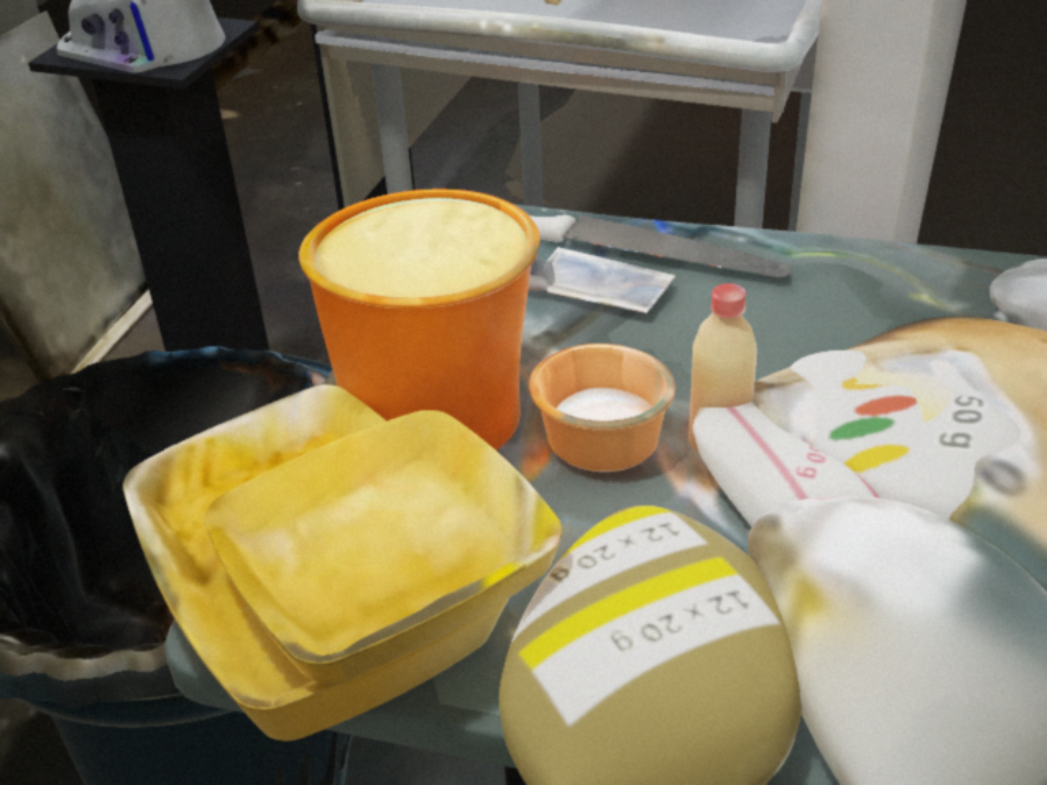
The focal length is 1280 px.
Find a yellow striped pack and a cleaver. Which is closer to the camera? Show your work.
Yellow striped pack: pixel (661, 645), depth ≈ 85.8 cm
Cleaver: pixel (625, 284), depth ≈ 133.0 cm
Depths: 85.8 < 133.0
Closer: yellow striped pack
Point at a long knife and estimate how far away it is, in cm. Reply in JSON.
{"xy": [642, 237], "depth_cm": 140.1}
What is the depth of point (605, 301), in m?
1.31
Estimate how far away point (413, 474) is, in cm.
101.3
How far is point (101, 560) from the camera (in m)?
1.55
